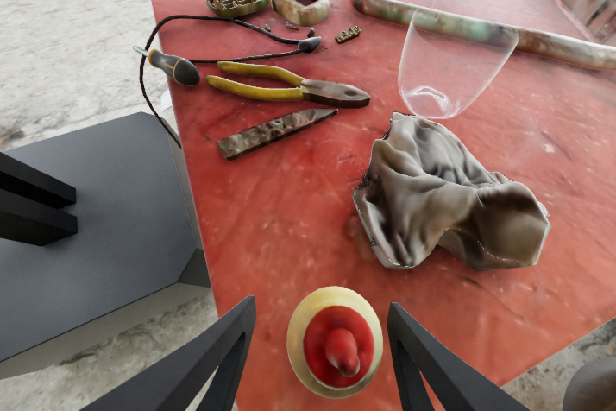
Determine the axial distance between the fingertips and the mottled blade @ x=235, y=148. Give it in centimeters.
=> 13.1
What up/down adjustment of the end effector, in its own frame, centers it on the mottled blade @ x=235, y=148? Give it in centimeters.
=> up by 5.8
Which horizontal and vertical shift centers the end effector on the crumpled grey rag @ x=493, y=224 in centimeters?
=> right by 11.1, up by 2.0
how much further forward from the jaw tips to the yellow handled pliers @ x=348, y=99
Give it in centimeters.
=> 17.6
